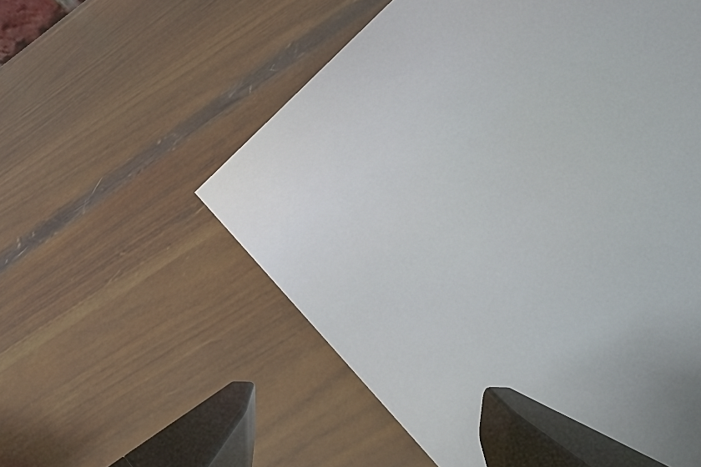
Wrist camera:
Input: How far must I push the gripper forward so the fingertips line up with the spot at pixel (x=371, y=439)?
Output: About 9.1 cm.
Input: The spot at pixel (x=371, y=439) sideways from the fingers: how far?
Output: Something like 1.2 cm right.
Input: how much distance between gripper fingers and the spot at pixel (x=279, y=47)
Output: Looks like 29.4 cm.
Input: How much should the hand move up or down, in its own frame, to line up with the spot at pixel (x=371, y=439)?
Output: Roughly 6.4 cm down.
